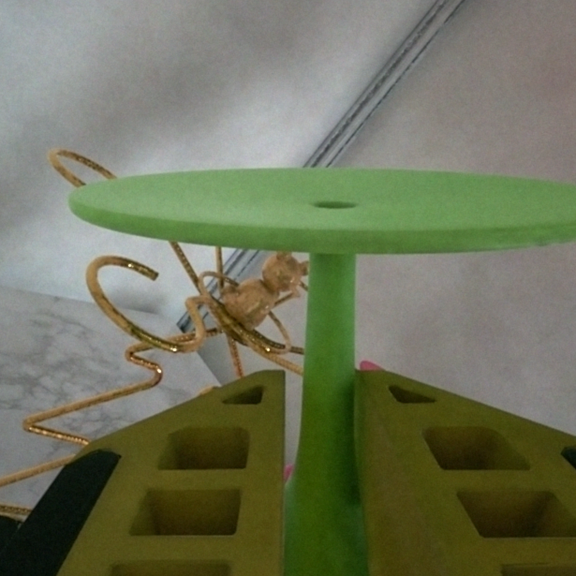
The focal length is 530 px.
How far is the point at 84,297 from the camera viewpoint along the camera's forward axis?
2.637 ft

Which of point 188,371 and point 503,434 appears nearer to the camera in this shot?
point 503,434

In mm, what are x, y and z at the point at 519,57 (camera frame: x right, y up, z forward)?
(356, 355, 817)

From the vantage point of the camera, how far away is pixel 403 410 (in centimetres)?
7.5

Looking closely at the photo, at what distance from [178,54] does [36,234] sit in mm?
289

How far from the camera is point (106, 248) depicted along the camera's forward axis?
76.5 cm

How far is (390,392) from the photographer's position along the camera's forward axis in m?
0.080

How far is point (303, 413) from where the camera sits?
0.089 metres

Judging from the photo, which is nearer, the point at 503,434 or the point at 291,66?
the point at 503,434

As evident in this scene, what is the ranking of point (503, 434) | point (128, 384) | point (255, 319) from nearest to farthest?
point (503, 434) < point (255, 319) < point (128, 384)

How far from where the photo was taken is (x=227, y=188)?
3.51 inches

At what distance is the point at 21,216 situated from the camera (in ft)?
2.101

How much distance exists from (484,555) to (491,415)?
0.028 meters

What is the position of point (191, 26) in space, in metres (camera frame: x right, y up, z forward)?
(-0.114, 0.307, 0.614)

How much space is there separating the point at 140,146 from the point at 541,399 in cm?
63.2

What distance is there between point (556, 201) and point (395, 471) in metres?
0.039

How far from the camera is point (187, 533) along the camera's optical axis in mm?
63
